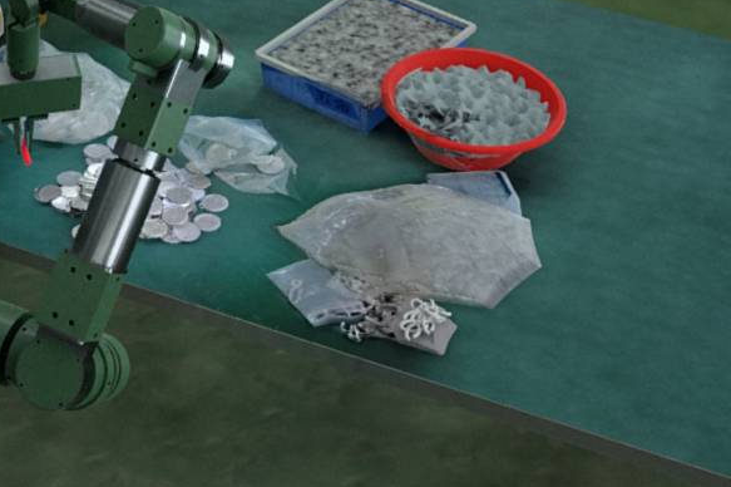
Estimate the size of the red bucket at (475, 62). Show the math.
Real size ≈ 29.0 cm
Edge pixels: (384, 109), (565, 109)
Size in pixels = 565 - 384 = 181 px
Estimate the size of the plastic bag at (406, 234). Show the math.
Real size ≈ 33.7 cm
Edge pixels: (313, 205), (531, 274)
Size in pixels = √((531 - 313)² + (274 - 205)²) = 229 px
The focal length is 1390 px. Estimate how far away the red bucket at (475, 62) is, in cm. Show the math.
Depth = focal length · real size / size in pixels = 1390 · 29.0 / 181 = 222.7 cm
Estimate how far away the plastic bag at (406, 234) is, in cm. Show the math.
Depth = focal length · real size / size in pixels = 1390 · 33.7 / 229 = 204.6 cm
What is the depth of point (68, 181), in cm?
213.6
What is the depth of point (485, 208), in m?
2.093
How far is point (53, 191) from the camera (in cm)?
211.1
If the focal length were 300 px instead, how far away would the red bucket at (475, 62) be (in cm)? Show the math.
Depth = focal length · real size / size in pixels = 300 · 29.0 / 181 = 48.1 cm
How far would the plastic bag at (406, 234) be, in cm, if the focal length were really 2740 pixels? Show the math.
Depth = focal length · real size / size in pixels = 2740 · 33.7 / 229 = 403.2 cm
